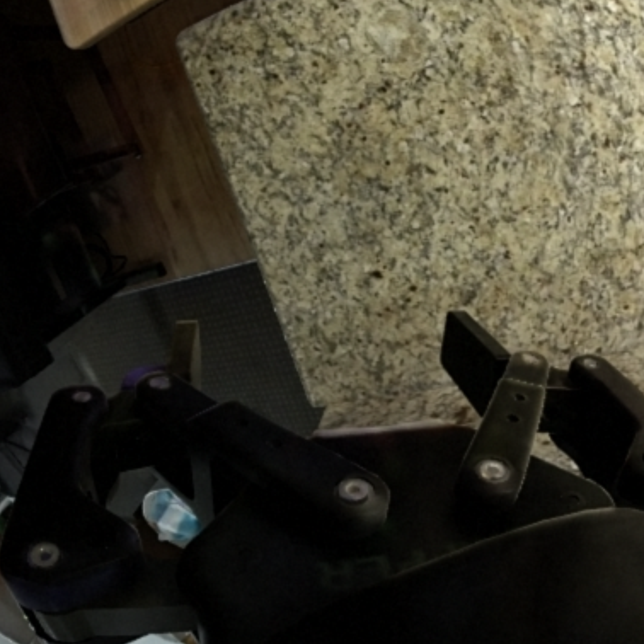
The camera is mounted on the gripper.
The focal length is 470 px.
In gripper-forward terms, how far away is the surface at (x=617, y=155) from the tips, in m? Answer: About 0.200 metres
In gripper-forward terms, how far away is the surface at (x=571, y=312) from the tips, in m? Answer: About 0.222 metres
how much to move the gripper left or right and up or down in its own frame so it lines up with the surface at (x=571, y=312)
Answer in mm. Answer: Right: 329 millimetres, down: 102 millimetres
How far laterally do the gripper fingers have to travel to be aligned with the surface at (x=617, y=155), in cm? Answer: Right: 34.0 centimetres
